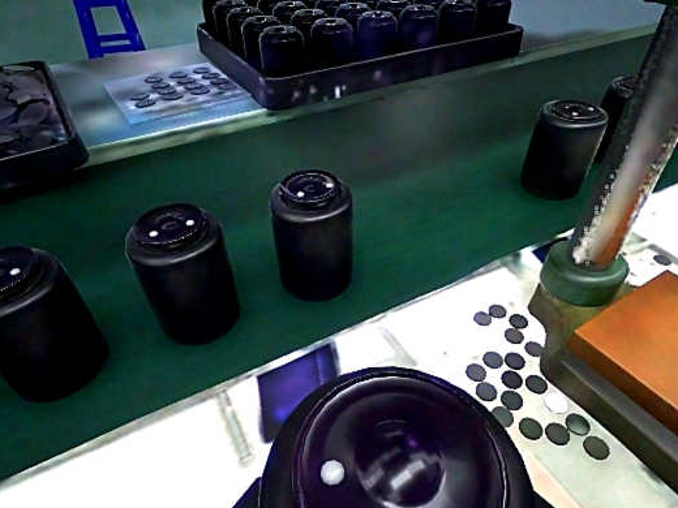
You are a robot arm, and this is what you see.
Out of the point at column 184, row 392 and the black round component seen at column 456, row 461, the one further from the camera is the point at column 184, row 392.
In camera coordinates, the point at column 338, row 430 has a depth of 0.10 metres.
Seen from the camera, the point at column 360, row 121 lies further off than the point at column 338, row 207 by about 0.31 metres.
